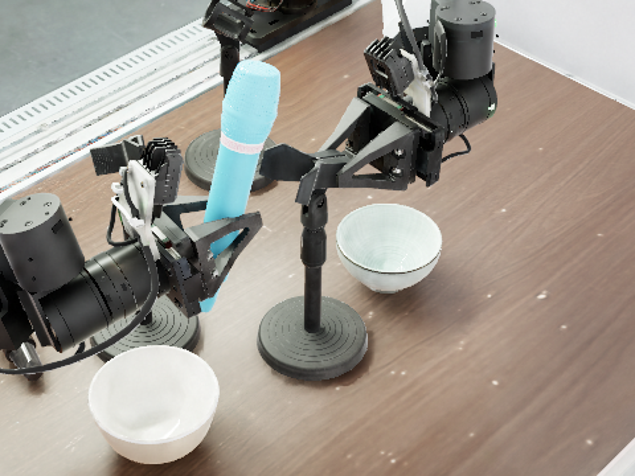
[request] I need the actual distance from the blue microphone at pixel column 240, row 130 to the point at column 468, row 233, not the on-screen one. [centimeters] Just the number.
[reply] 44
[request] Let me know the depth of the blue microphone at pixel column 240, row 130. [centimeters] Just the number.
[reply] 104
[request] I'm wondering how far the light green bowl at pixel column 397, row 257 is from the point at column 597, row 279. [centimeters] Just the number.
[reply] 21
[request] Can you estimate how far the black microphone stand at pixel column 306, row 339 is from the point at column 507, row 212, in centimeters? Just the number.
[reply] 32
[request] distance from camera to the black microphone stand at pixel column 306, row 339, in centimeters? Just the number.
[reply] 125
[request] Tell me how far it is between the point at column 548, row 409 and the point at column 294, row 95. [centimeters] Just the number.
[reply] 58
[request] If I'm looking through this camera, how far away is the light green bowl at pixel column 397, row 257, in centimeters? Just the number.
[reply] 136
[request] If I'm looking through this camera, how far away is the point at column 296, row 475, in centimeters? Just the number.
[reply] 115
